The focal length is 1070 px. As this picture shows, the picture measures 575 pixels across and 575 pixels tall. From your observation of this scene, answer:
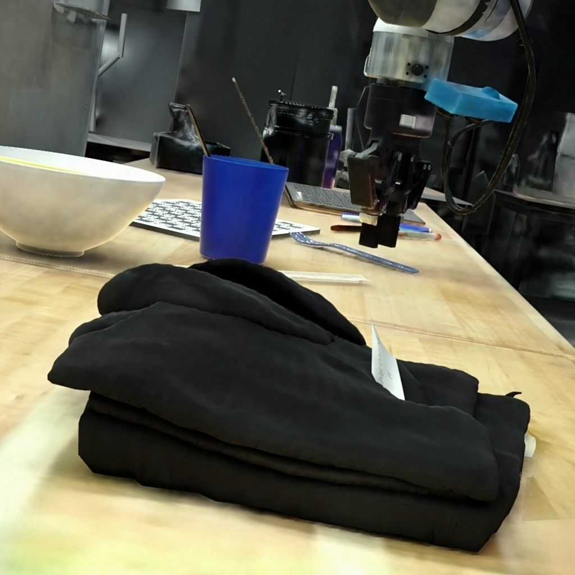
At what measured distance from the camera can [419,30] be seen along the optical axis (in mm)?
1113

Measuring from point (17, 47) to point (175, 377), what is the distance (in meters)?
1.44

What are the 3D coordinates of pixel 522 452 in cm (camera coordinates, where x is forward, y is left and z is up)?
(50.5, -11.1, -7.8)

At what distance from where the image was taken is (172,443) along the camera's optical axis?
41.1 centimetres

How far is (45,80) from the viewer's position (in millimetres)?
1956

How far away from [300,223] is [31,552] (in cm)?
115.3

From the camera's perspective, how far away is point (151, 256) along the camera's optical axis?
3.205 feet

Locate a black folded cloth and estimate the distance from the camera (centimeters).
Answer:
[370, 423], 42.6 centimeters

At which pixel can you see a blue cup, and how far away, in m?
(227, 222), 0.997 m

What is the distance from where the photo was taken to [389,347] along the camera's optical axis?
0.77 m

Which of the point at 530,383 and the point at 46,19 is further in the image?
the point at 46,19

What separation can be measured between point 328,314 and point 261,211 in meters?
0.45

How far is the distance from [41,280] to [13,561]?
0.47 metres

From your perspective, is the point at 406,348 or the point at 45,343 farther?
the point at 406,348

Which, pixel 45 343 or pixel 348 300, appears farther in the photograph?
pixel 348 300

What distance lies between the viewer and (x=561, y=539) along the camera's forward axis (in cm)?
44.2

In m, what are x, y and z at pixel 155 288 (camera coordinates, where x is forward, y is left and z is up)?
(0.518, 0.064, -0.001)

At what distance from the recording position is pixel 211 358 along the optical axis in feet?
1.45

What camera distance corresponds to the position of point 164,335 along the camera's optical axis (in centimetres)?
45.4

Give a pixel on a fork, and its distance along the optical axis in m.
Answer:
(398, 266), 1.170 m
